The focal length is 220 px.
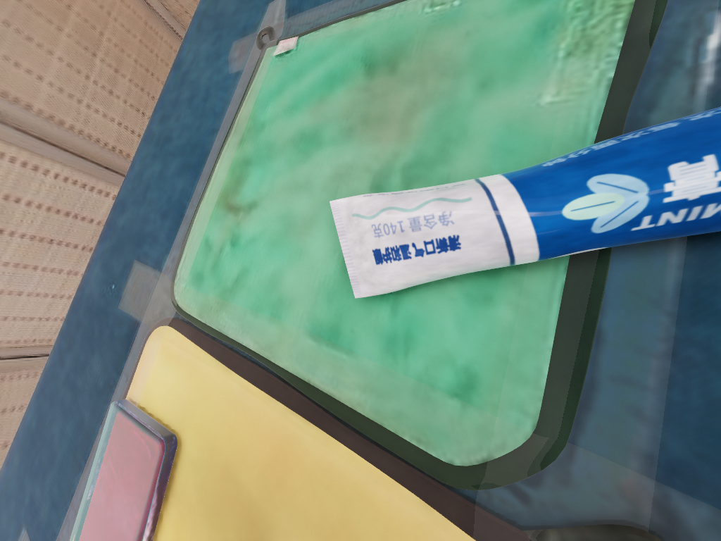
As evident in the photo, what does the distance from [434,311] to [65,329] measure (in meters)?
0.468

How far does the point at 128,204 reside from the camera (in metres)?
0.297

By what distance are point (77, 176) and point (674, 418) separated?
29.55 inches

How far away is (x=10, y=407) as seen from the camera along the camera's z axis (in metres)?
0.476

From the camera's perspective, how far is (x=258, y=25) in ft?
0.837

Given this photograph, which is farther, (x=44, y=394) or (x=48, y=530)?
(x=44, y=394)

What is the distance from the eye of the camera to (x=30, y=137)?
1.155 feet

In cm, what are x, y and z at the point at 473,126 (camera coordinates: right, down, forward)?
(6.2, -7.9, 12.2)

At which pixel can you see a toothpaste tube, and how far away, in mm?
[659, 181], 61 mm

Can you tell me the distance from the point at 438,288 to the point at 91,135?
2.241 ft

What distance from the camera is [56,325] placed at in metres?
0.527

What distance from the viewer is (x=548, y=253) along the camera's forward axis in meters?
0.078

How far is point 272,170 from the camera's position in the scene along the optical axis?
18.4cm

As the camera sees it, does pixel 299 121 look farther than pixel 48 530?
No

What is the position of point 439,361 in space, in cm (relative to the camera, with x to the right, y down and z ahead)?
(3.7, 4.3, 10.4)

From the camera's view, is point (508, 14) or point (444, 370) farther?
point (508, 14)

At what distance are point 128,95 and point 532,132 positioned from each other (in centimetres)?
78.4

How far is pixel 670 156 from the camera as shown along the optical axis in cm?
6.1
